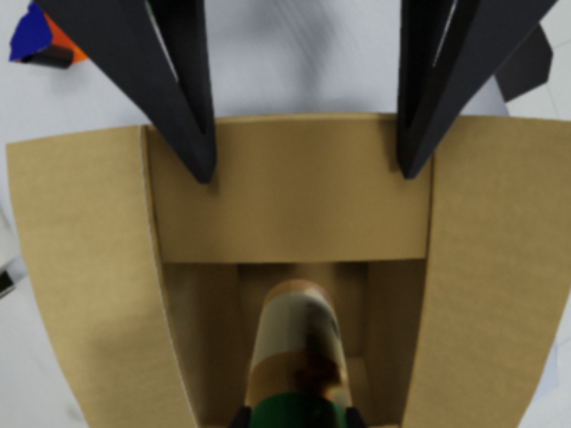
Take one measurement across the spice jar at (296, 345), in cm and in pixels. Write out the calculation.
True size ≈ 3.4 cm
Edge pixels: (255, 344), (341, 347)
Apparent size = √((341 - 255)² + (347 - 344)²) = 86 px
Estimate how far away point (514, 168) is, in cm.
8.8
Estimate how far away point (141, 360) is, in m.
0.121
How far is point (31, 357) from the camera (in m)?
0.219
